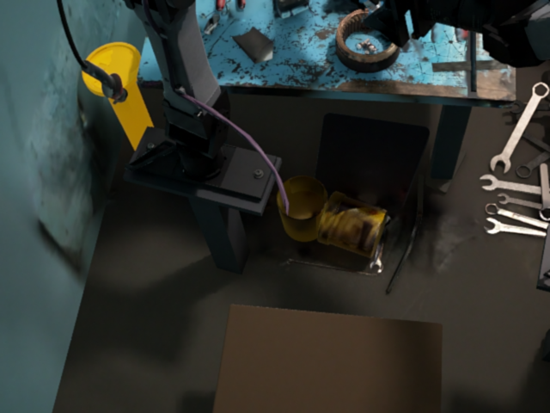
How far from the stained yellow container seen at (365, 231) is the dark grey flat strip seen at (446, 66)?
[A] 57.6 cm
[B] 19.5 cm
[C] 33.5 cm
[C]
How far from the spot at (369, 389) is the spot at (194, 108)?
[A] 148.5 cm
[B] 47.7 cm
[C] 101.7 cm
[D] 69.6 cm
[B]
How far from the copper wound stator ring seen at (346, 53) is the silver spanner seen at (540, 224)?
[A] 26.8 cm
[B] 55.1 cm
[B]
How far from the spot at (528, 35) is the spot at (356, 3)?
[A] 61.4 cm
[B] 15.1 cm
[C] 123.6 cm
[D] 30.5 cm
[D]
How far from the spot at (211, 176) is the spot at (227, 376)?
[A] 47.9 cm
[B] 30.0 cm
[B]
